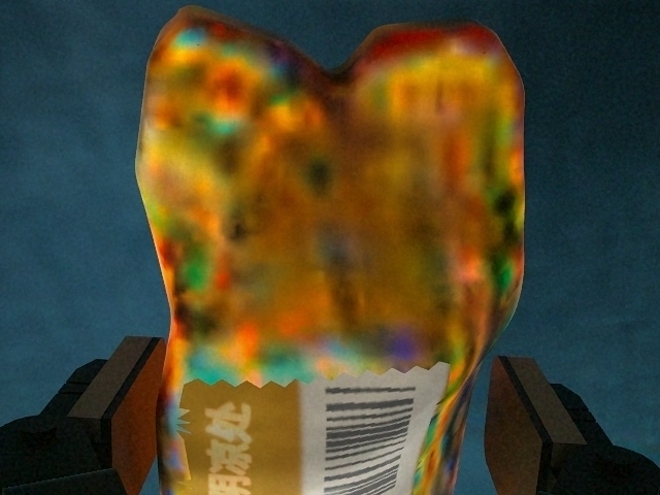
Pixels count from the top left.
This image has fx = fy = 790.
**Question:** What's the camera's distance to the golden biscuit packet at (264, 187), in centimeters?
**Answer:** 12.2 cm

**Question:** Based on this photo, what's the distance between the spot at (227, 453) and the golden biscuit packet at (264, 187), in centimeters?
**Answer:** 4.2 cm

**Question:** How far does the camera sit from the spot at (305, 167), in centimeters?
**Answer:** 12.2 cm

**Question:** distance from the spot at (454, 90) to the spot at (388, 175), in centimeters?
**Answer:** 1.7 cm

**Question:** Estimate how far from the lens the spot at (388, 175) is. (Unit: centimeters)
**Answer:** 12.1 cm

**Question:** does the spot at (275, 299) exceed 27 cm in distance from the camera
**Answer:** No

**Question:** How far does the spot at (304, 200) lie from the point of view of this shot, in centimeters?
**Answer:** 12.4 cm

